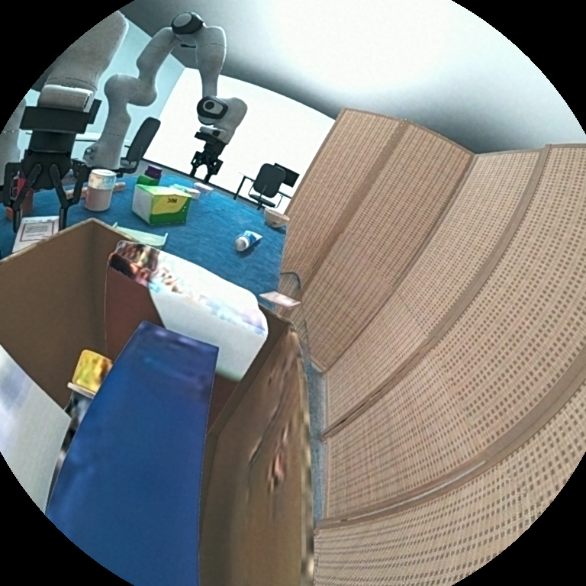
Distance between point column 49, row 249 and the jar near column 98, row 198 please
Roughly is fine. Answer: approximately 48 centimeters
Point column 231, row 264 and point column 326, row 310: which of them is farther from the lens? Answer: point column 326, row 310
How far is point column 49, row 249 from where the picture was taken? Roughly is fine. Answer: approximately 7 centimeters
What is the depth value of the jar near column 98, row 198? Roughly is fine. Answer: approximately 36 centimeters
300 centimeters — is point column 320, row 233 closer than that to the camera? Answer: yes
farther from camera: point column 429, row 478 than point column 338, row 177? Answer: no
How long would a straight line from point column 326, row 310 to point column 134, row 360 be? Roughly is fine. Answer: approximately 146 centimeters
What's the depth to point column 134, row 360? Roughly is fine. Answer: approximately 7 centimeters
